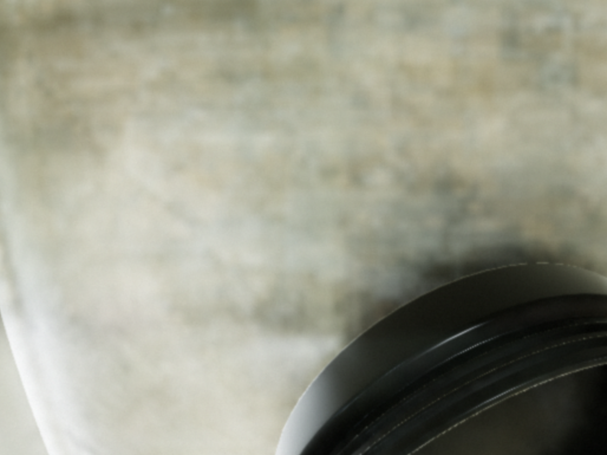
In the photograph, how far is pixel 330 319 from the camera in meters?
0.11

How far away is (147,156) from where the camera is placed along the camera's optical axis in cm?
10.2

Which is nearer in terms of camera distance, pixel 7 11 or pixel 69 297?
pixel 7 11

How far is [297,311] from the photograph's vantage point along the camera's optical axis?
0.358ft

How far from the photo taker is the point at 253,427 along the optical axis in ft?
0.39

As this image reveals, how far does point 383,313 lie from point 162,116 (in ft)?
0.21

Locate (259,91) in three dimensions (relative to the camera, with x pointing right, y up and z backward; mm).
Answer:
(-9, 28, -95)

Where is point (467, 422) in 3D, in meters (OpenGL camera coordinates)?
(0.034, -0.039, -0.089)

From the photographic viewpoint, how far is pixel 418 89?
9.1 centimetres

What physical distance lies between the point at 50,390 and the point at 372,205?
0.353 feet

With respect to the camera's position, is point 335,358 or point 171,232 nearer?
point 335,358

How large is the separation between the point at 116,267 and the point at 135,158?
2.8 centimetres

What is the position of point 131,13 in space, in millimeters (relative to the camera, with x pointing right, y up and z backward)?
(-36, 47, -93)

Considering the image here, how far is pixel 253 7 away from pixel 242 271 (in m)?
0.06

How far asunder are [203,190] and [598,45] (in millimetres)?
91

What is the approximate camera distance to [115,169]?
0.10 metres

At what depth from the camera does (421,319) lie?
0.07 meters

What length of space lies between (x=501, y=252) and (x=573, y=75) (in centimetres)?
4.1

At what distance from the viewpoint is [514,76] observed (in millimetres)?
88

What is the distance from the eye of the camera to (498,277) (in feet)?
0.25
